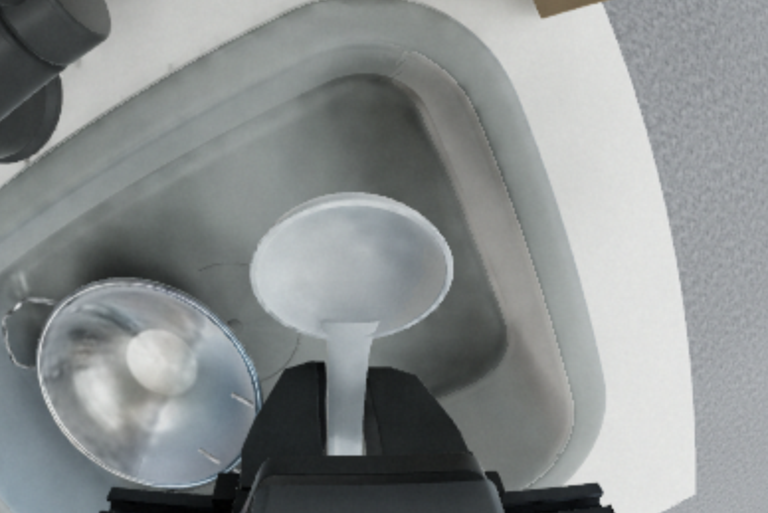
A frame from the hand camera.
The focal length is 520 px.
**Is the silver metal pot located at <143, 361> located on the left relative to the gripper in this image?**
yes

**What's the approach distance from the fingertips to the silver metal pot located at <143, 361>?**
Something like 8.4 centimetres.

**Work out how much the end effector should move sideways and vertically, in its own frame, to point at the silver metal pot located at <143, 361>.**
Move 8.9 centimetres to the left and 3.7 centimetres down.

